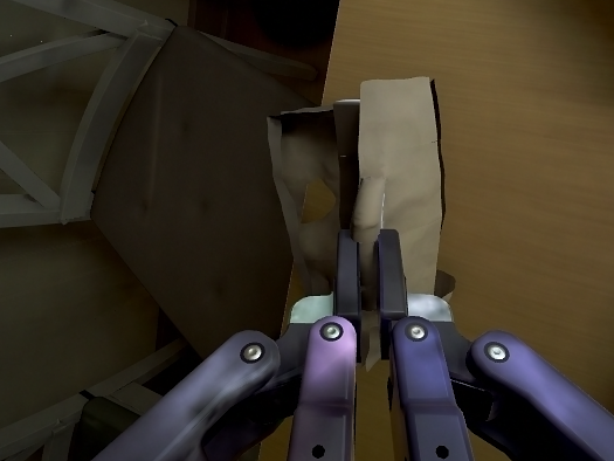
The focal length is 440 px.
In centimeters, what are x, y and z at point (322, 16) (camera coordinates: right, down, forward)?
(4.2, -49.4, 98.7)

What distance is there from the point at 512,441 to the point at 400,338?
0.038 m

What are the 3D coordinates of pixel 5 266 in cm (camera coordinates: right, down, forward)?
(-54.5, 6.1, 88.0)

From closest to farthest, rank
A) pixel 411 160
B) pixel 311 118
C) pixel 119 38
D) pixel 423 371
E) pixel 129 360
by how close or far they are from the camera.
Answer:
1. pixel 423 371
2. pixel 411 160
3. pixel 311 118
4. pixel 119 38
5. pixel 129 360

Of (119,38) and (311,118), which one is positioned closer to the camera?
(311,118)

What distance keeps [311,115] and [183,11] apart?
949 millimetres

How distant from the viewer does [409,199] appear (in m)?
0.155

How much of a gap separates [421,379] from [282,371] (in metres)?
0.033

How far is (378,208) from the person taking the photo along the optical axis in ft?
0.446

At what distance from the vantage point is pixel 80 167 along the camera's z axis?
0.696 meters

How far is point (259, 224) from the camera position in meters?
0.596

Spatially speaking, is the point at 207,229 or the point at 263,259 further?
the point at 207,229

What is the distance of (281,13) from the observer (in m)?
1.036

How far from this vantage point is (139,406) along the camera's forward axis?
910mm

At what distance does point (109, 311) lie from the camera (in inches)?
44.57

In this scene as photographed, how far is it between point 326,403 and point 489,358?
38 millimetres

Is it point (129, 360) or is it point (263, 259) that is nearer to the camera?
point (263, 259)

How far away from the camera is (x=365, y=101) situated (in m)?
0.143

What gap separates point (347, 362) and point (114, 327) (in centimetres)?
117.8

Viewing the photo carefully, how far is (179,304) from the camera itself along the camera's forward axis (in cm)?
69.5

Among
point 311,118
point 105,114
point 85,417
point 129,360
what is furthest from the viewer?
point 129,360

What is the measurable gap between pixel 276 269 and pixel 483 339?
500mm

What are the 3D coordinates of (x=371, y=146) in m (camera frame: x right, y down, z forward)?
(0.023, -0.028, 0.145)
